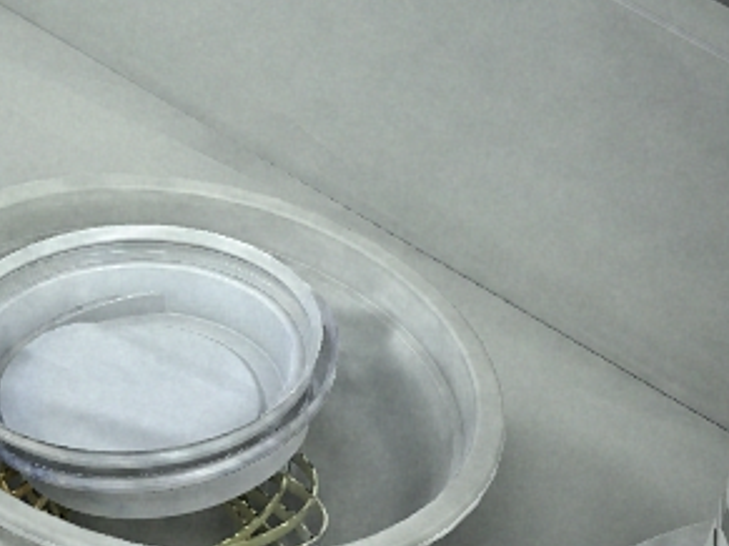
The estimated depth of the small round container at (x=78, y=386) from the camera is 1104 mm.
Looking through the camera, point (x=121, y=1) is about 1269 mm away.
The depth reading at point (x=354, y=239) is 1143 mm.
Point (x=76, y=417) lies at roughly 1095 mm from the camera.
